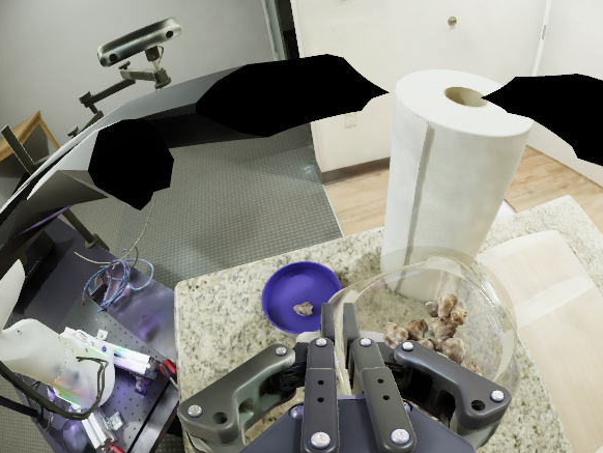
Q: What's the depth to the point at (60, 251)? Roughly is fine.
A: approximately 96 cm
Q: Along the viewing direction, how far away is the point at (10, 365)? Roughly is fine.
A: approximately 33 cm
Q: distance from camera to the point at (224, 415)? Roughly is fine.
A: approximately 10 cm
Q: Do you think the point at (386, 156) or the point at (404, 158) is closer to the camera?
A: the point at (404, 158)
